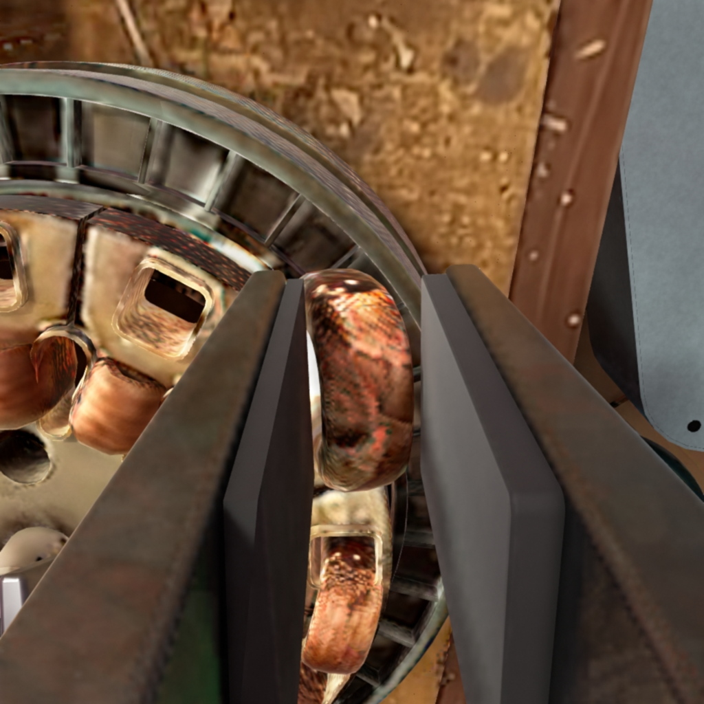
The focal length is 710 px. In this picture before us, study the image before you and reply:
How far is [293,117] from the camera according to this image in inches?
6.87

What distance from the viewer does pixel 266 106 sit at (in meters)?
0.17

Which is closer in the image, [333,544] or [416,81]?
[333,544]

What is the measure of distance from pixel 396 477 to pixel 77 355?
0.436ft

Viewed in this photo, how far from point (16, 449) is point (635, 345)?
1.836 feet

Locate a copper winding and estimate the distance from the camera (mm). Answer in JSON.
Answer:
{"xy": [346, 562], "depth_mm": 144}

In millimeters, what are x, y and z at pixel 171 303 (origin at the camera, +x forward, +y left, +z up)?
(192, 49, 13)

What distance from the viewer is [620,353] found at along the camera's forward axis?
655mm

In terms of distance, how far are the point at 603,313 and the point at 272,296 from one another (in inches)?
25.78

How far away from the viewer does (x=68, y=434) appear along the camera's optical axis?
0.13m

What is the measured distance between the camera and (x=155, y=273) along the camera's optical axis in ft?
0.47

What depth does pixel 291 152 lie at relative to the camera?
140mm

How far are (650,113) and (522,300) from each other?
0.42 meters

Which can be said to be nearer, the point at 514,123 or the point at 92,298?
the point at 92,298

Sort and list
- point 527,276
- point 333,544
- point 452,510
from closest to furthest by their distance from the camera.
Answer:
1. point 452,510
2. point 333,544
3. point 527,276

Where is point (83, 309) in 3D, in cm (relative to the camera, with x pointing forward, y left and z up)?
(12.3, 4.7, 0.7)

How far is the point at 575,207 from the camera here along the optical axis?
185mm

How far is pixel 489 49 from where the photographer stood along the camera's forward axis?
169mm
